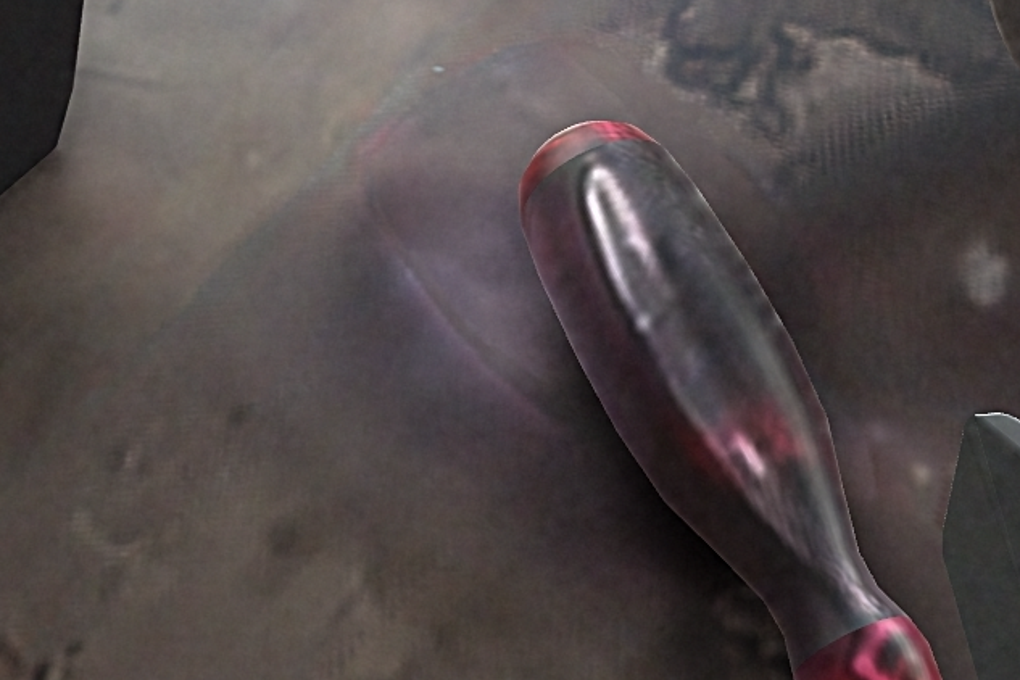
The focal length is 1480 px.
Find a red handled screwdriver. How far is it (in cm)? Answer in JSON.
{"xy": [711, 413], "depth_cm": 23.0}
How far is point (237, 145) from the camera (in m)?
0.305
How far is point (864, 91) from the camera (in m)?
0.308
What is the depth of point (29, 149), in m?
0.299
